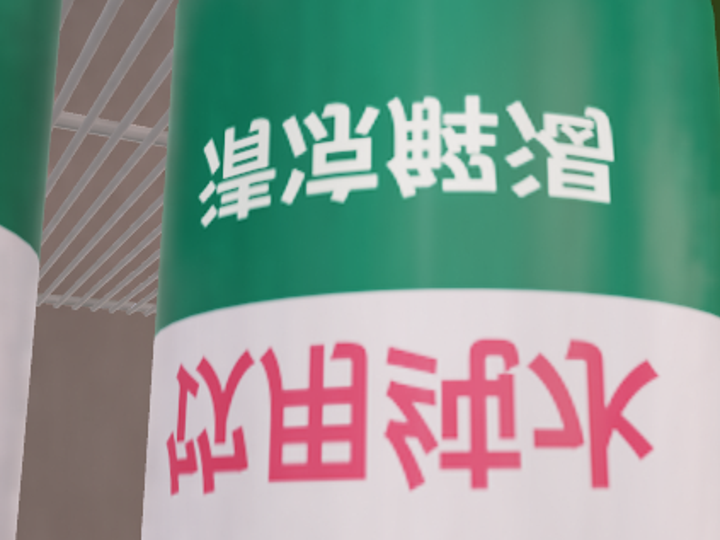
What's the depth to the spot at (477, 457)? Answer: 7.4 centimetres
What's the z-distance of the spot at (576, 178) from the camera? Answer: 8.0 centimetres
If you measured straight from the spot at (220, 67) to the spot at (576, 178) with a ruler, what would you get? Answer: 3.5 centimetres
So how far away from us is the spot at (387, 418) in this picture? Answer: 7.5 centimetres
Give me the range from the camera to the spot at (174, 152). Answer: 9.9 centimetres
